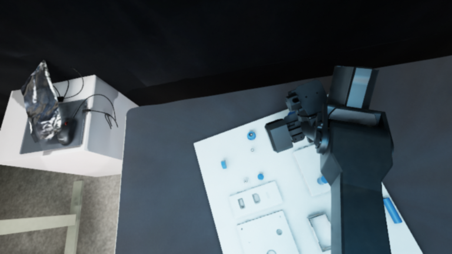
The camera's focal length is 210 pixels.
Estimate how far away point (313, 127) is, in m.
0.362
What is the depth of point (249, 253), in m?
0.463
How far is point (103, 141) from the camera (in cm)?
103.4
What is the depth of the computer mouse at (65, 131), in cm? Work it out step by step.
Physical size ≈ 11.1 cm
Endpoints: (60, 142), (73, 119)
Size in pixels = √((73 - 60)² + (142 - 119)²) = 26 px
Distance = focal length × physical size / size in pixels = 210 × 11.1 / 26 = 89.7 cm
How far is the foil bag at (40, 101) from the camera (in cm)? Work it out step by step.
Physical size ≈ 28.5 cm
Endpoints: (34, 71), (48, 138)
Size in pixels = √((48 - 34)² + (138 - 71)²) = 68 px
Distance = focal length × physical size / size in pixels = 210 × 28.5 / 68 = 88.0 cm
